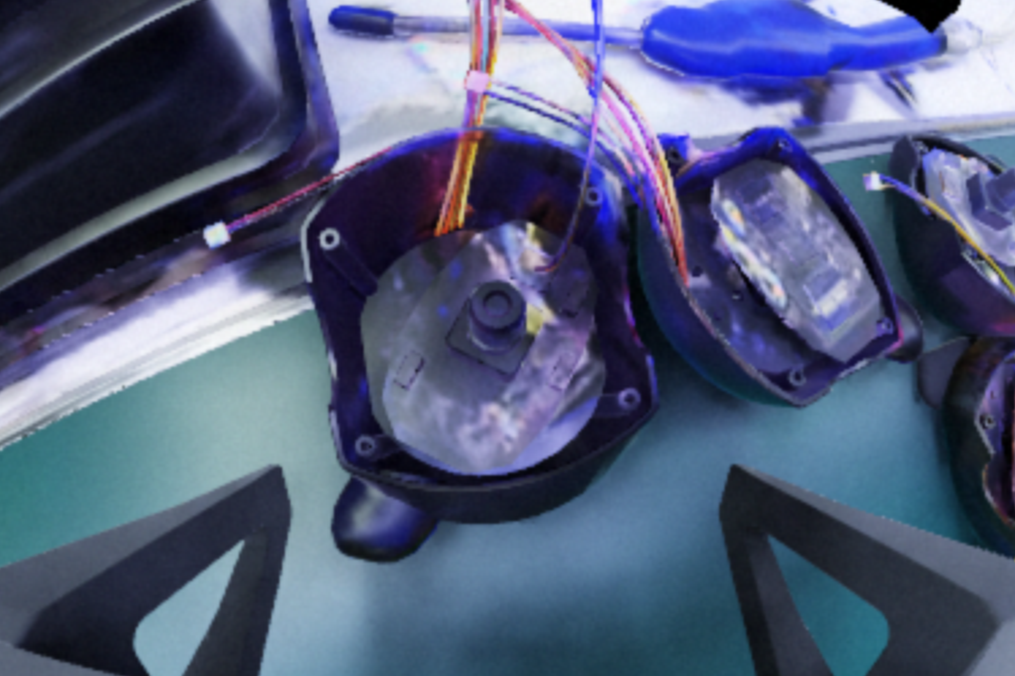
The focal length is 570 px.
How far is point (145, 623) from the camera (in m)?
0.153
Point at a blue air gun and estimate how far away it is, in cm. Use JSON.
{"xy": [796, 28], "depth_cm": 15.2}
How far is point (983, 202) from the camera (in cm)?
13.8
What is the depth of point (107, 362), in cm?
15.6
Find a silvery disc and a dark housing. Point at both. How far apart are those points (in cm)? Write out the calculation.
Silvery disc: at (473, 351), depth ≈ 12.7 cm
Dark housing: at (967, 294), depth ≈ 13.5 cm
Gap in the image plane ≈ 15.9 cm
Depth gap = 13.5 − 12.7 = 0.8 cm
Distance = √(gap in the image plane² + depth gap²) = √(15.9² + 0.8²) = 15.9 cm
